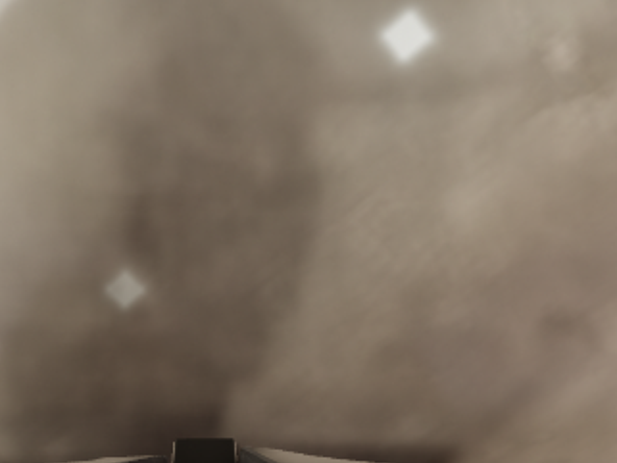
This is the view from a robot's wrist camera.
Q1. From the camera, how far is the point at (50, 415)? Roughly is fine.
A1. 4 inches

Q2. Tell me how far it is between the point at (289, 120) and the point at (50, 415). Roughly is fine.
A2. 3 inches

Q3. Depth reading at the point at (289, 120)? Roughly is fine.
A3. 3 inches

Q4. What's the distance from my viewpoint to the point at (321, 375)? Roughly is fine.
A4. 4 inches

